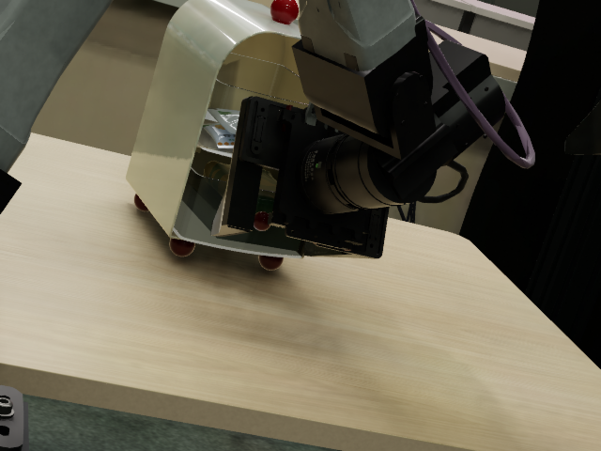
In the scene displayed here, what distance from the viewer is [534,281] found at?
244.9cm

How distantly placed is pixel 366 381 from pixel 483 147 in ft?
6.09

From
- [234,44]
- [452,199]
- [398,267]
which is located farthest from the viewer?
[452,199]

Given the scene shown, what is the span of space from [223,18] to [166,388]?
38.2 cm

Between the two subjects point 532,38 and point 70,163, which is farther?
point 532,38

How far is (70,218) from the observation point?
42.54 inches

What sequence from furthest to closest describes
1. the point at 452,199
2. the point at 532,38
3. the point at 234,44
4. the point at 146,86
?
the point at 452,199, the point at 146,86, the point at 532,38, the point at 234,44

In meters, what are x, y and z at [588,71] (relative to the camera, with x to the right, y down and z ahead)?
(0.559, -0.298, 2.398)

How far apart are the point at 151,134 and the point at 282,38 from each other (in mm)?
164

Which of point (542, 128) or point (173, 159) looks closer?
point (173, 159)

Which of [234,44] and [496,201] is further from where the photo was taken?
[496,201]

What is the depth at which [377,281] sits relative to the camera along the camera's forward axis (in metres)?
1.18

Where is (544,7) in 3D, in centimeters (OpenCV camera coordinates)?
(46.2, -41.2, 234.4)

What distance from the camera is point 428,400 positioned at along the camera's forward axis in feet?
3.02

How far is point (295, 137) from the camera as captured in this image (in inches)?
36.37

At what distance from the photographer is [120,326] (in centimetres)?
87.8

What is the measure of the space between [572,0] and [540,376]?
1.45m

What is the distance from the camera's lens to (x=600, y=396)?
3.445 feet

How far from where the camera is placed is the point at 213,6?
42.99 inches

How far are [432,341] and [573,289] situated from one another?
1.39 metres

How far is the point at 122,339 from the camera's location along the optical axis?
2.809 feet

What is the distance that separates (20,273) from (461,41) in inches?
83.44

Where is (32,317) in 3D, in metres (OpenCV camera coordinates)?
(-0.184, 0.063, 0.847)
